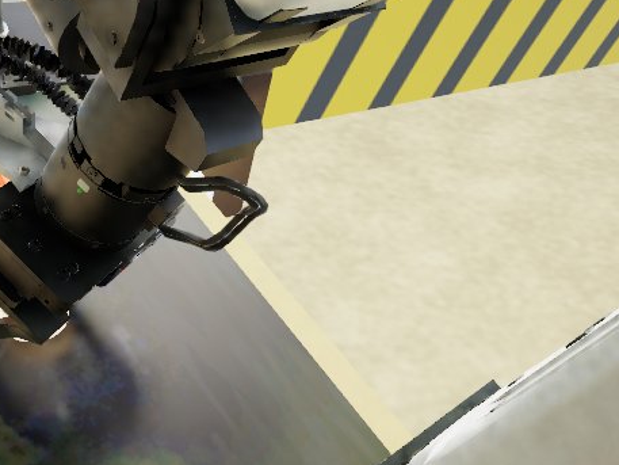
Checking: how far is the spot at (39, 201) from my camera right now?
A. 6.6cm
B. 14.4cm
C. 68.9cm
D. 31.5cm

D. 31.5cm

I'm trying to tell which is farther from the camera, the spot at (68, 281) or the spot at (114, 33).
A. the spot at (114, 33)
B. the spot at (68, 281)

B. the spot at (68, 281)

Of the spot at (25, 319) and the spot at (612, 419), which sits deeper in the scene?
A. the spot at (612, 419)
B. the spot at (25, 319)

B. the spot at (25, 319)

